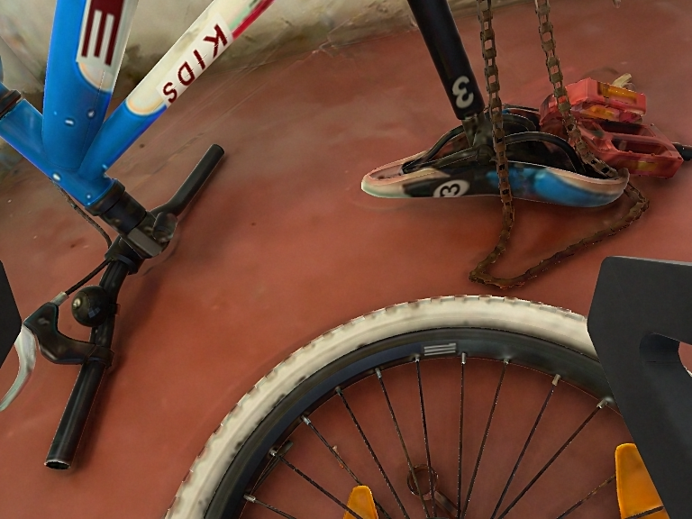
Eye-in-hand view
When you look at this picture and think about how far things are from the camera, which would you say is nearer, the point at column 62, row 272 or the red pedal at pixel column 651, row 157?
Answer:
The red pedal at pixel column 651, row 157, it seems.
Which is further off, the point at column 490, row 180 or the point at column 4, row 241?
Answer:
The point at column 4, row 241 is more distant.
I want to know how far the rusty bike chain at pixel column 543, row 266 is from the camera. Report lengths in inches.
Answer:
About 16.2 inches.
Find the distance between the point at column 3, row 490 and the camera. Report lengths in inches.
Answer:
Approximately 17.4 inches.
Give the depth of the point at column 333, row 469 relative to the camera. Report lengths in inches.
Answer:
The depth is 14.3 inches.
How far from the camera would you say the point at column 398, row 516 is, in inches?
Answer:
Depth: 12.9 inches.
The point at column 397, row 420 is how far from the camera, in inches?
Answer:
Estimated at 14.6 inches.
